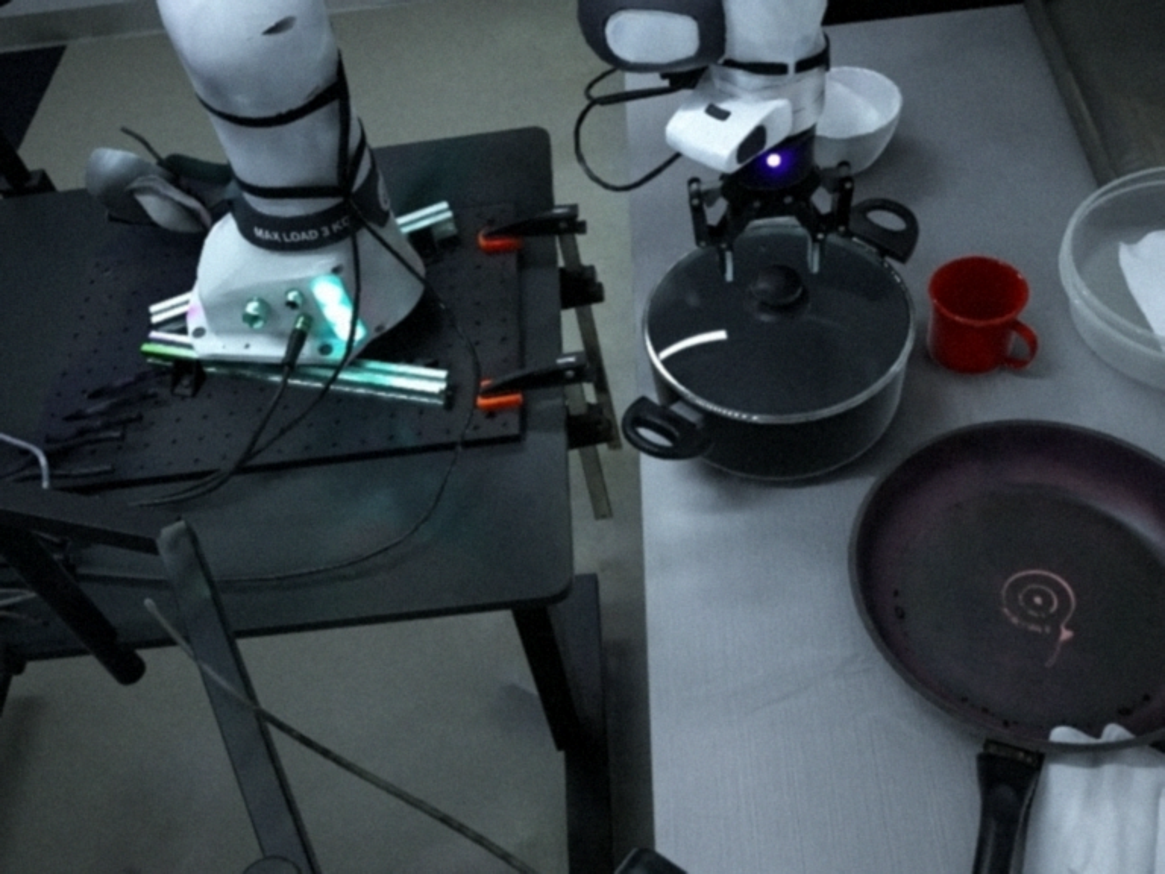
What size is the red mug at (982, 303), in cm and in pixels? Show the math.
True size ≈ 11.2 cm
Edges: (982, 256), (982, 372)
Apparent size = 372 - 256 = 116 px
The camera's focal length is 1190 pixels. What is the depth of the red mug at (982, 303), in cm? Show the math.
Depth = focal length · true size / apparent size = 1190 · 11.2 / 116 = 114.9 cm
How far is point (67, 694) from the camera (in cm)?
215.3
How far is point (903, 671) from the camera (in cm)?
92.4
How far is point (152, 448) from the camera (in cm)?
108.5
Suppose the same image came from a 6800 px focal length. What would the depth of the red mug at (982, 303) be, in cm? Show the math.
Depth = focal length · true size / apparent size = 6800 · 11.2 / 116 = 656.6 cm
